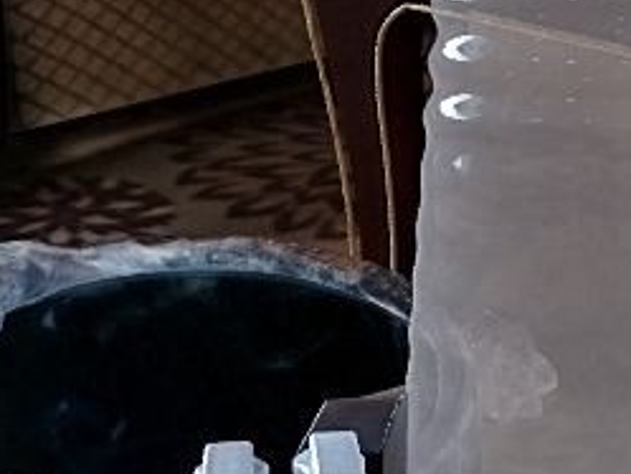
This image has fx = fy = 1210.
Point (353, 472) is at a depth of 14.6 centimetres.
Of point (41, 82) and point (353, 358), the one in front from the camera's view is point (353, 358).
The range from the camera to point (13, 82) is 132.8 centimetres.
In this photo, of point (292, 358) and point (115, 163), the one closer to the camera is point (292, 358).
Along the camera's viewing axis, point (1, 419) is 58.2 centimetres out.
